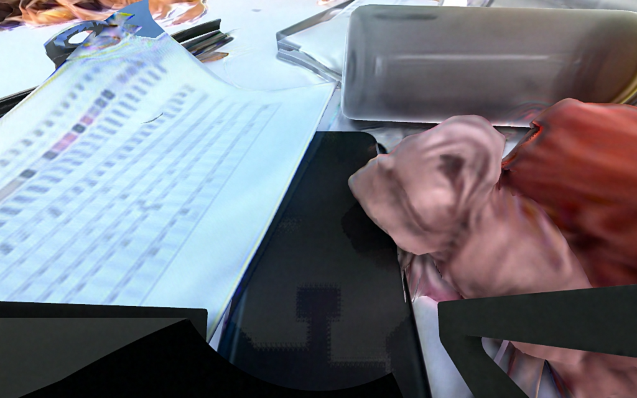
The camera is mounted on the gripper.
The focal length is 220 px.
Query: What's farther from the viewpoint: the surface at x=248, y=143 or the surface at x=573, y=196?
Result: The surface at x=248, y=143.
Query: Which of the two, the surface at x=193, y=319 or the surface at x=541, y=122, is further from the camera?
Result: The surface at x=541, y=122.
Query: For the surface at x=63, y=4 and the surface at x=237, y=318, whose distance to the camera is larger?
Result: The surface at x=63, y=4.
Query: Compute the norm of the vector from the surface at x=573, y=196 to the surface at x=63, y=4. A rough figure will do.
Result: 22 inches.
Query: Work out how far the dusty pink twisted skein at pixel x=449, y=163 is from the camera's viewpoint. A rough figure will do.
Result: 4 inches.
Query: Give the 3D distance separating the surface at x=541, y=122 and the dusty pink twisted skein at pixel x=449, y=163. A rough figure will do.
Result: 2 inches.
